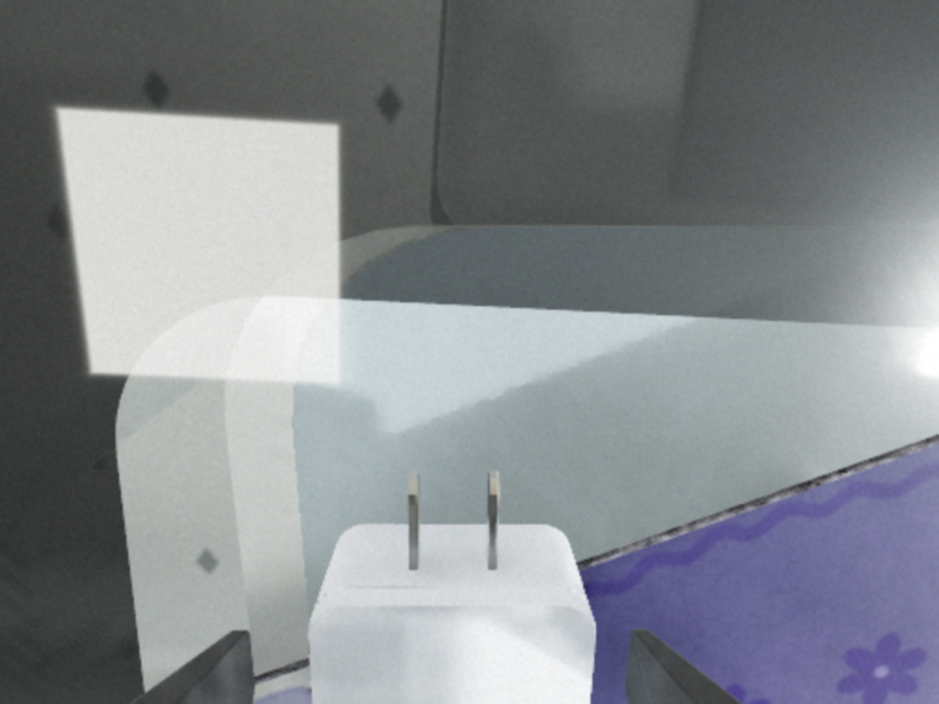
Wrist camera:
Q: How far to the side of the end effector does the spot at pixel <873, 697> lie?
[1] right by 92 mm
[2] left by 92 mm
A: 1
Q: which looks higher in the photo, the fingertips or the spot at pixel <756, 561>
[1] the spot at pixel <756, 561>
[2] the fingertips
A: 1
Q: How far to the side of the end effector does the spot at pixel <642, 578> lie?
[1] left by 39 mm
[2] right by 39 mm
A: 2
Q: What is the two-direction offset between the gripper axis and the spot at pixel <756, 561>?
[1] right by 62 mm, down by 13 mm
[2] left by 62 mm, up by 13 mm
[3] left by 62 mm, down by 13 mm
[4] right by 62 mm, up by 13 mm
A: 4
